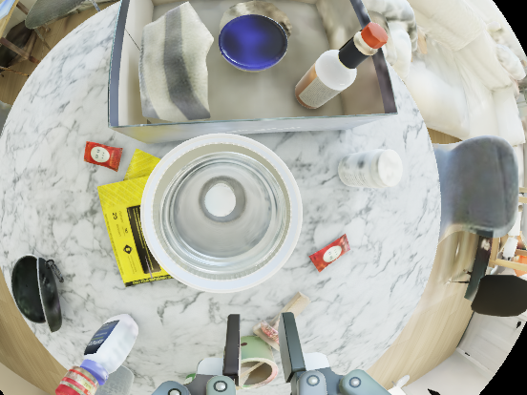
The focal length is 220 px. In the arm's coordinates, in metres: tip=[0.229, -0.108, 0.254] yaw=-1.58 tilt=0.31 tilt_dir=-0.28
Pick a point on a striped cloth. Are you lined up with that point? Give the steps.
Striped cloth: pixel (185, 44)
Going straight down, the gripper lands at: (237, 235)
Error right in the image: about -0.060 m
Error up in the image: about 0.222 m
Image right, in the arm's axes = (cos(yaw), sin(yaw)) = (cos(-1.58), sin(-1.58)) = (-0.009, -1.000)
Image up, in the arm's axes = (-sin(yaw), cos(yaw)) = (1.000, -0.009)
Move = error right * image right + error up * image up = -0.060 * (-0.009, -1.000) + 0.222 * (1.000, -0.009) = (0.223, 0.058) m
New position = tip + move = (0.229, -0.108) + (0.223, 0.058) = (0.452, -0.050) m
Distance to move = sqrt(0.223^2 + 0.058^2) = 0.230 m
Lined up (within 0.02 m)? 0.230 >= 0.02, so no
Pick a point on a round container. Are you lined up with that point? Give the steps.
Round container: pixel (248, 234)
Going straight down, the gripper lands at: (237, 235)
Error right in the image: about 0.007 m
Error up in the image: about 0.024 m
Image right, in the arm's axes = (cos(yaw), sin(yaw)) = (cos(-1.58), sin(-1.58)) = (-0.009, -1.000)
Image up, in the arm's axes = (-sin(yaw), cos(yaw)) = (1.000, -0.009)
Move = error right * image right + error up * image up = 0.007 * (-0.009, -1.000) + 0.024 * (1.000, -0.009) = (0.024, -0.007) m
New position = tip + move = (0.229, -0.108) + (0.024, -0.007) = (0.253, -0.115) m
Distance to move = sqrt(0.024^2 + (-0.007)^2) = 0.025 m
Lined up (within 0.02 m)? 0.025 >= 0.02, so no
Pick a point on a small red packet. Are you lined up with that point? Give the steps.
Small red packet: pixel (326, 255)
Going straight down, the gripper lands at: (237, 235)
Error right in the image: about 0.139 m
Error up in the image: about -0.038 m
Image right, in the arm's axes = (cos(yaw), sin(yaw)) = (cos(-1.58), sin(-1.58)) = (-0.009, -1.000)
Image up, in the arm's axes = (-sin(yaw), cos(yaw)) = (1.000, -0.009)
Move = error right * image right + error up * image up = 0.139 * (-0.009, -1.000) + (-0.038) * (1.000, -0.009) = (-0.039, -0.139) m
New position = tip + move = (0.229, -0.108) + (-0.039, -0.139) = (0.190, -0.247) m
Distance to move = sqrt((-0.039)^2 + (-0.139)^2) = 0.144 m
Lined up (within 0.02 m)? 0.144 >= 0.02, so no
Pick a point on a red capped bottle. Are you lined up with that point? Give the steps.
Red capped bottle: pixel (326, 70)
Going straight down, the gripper lands at: (237, 235)
Error right in the image: about 0.090 m
Error up in the image: about 0.200 m
Image right, in the arm's axes = (cos(yaw), sin(yaw)) = (cos(-1.58), sin(-1.58)) = (-0.009, -1.000)
Image up, in the arm's axes = (-sin(yaw), cos(yaw)) = (1.000, -0.009)
Move = error right * image right + error up * image up = 0.090 * (-0.009, -1.000) + 0.200 * (1.000, -0.009) = (0.199, -0.092) m
New position = tip + move = (0.229, -0.108) + (0.199, -0.092) = (0.428, -0.200) m
Distance to move = sqrt(0.199^2 + (-0.092)^2) = 0.219 m
Lined up (within 0.02 m)? 0.219 >= 0.02, so no
